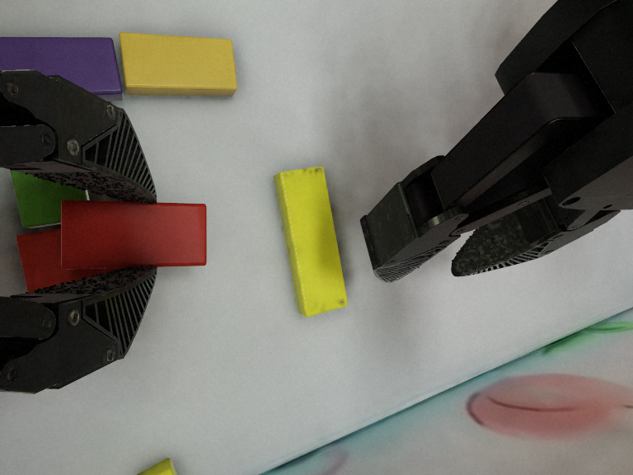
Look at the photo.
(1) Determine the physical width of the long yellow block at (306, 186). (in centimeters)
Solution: The long yellow block at (306, 186): about 3.3 cm.
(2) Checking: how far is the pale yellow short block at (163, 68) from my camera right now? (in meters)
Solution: Approximately 0.230 m.
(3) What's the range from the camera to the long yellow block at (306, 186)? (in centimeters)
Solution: It's 26.2 cm away.
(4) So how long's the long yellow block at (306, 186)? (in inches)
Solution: I'd put the long yellow block at (306, 186) at 3.6 in.
